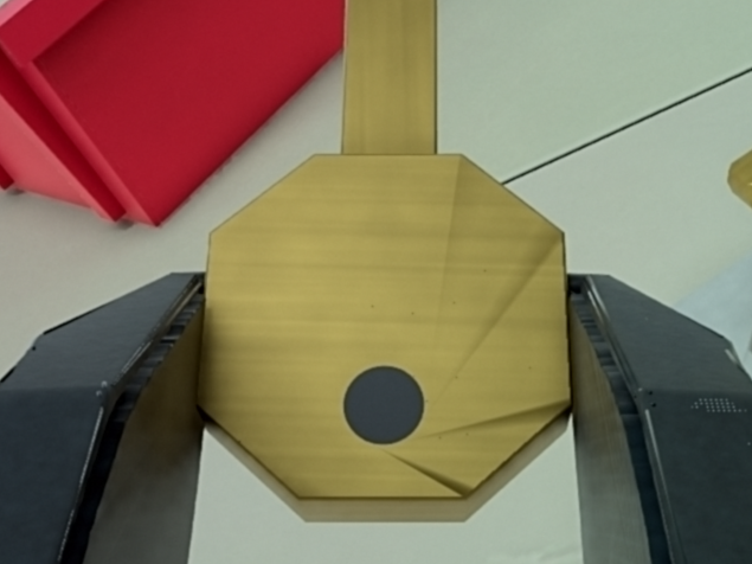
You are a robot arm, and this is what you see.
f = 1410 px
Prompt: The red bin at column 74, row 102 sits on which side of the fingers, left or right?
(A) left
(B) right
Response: A

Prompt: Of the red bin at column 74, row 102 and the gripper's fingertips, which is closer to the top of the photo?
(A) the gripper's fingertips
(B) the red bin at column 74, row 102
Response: B

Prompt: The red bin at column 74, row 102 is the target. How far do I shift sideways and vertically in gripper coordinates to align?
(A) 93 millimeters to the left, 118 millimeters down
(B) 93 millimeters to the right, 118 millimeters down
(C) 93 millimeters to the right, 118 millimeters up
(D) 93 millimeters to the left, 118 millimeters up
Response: A

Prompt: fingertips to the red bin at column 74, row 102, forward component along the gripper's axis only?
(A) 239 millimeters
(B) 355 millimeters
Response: A

